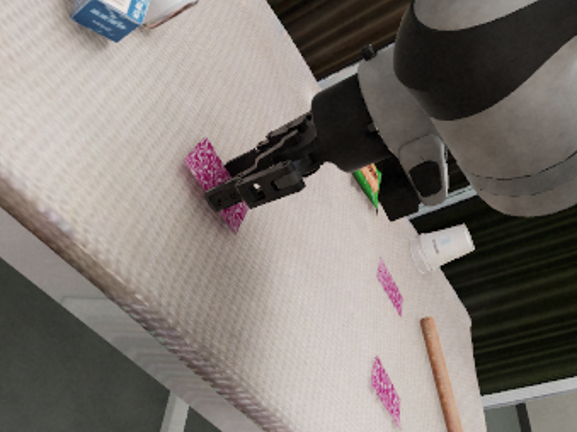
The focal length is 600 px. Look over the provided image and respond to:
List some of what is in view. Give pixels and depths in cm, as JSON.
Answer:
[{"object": "brown stick", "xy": [438, 363], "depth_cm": 97.9}, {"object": "pink patterned rectangular block", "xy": [201, 164], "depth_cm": 56.2}]

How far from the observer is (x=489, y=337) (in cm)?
137.7

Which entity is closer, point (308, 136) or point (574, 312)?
point (308, 136)

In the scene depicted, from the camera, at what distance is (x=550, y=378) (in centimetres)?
136.8

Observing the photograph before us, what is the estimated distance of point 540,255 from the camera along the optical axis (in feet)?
4.379

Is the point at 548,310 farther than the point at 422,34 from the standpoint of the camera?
Yes

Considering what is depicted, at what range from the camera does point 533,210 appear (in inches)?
15.66

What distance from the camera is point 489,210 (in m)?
1.414

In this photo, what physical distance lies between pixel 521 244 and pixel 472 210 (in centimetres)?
14.4

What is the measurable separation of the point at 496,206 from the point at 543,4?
15.1cm

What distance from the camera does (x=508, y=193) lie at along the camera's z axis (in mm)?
391

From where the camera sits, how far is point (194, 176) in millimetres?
543

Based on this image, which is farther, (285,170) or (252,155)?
(252,155)

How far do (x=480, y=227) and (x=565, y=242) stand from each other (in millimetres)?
178

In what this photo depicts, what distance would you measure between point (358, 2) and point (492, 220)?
2.088 feet

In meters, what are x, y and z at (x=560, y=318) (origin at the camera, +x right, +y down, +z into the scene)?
(0.588, 0.223, 1.314)

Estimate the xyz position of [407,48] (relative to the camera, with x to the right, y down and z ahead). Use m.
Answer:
(0.066, -0.094, 0.340)

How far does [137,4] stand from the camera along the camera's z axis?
47.5cm
